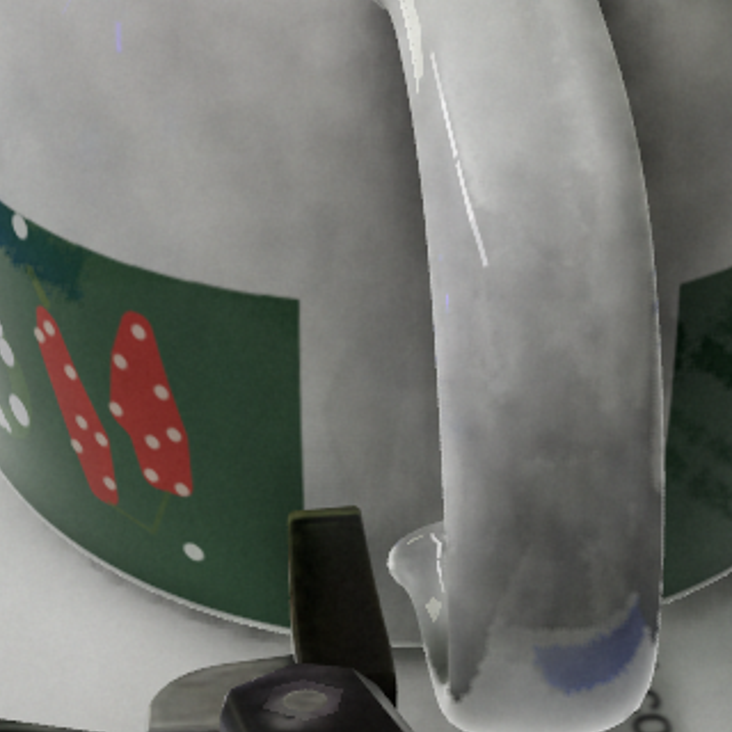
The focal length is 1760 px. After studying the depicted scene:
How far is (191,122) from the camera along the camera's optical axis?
0.159 metres

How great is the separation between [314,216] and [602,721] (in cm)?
5.1

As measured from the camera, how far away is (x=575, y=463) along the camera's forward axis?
13.2cm

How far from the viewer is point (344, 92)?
0.506ft

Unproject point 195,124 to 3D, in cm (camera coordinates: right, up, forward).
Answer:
(-1.6, 2.2, 15.9)

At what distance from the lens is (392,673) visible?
0.134 m

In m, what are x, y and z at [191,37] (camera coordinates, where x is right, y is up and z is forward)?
(-0.016, 0.030, 0.156)

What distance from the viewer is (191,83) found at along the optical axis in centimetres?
15.8

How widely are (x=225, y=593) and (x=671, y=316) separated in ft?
0.187

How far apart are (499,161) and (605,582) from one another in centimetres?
3.3

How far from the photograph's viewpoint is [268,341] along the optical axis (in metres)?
0.168

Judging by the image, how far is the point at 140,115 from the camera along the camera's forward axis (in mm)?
161

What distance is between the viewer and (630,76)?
0.512 feet

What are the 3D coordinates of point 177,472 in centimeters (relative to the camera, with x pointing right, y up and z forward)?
(-2.0, -1.1, 18.2)

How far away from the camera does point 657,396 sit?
0.437ft
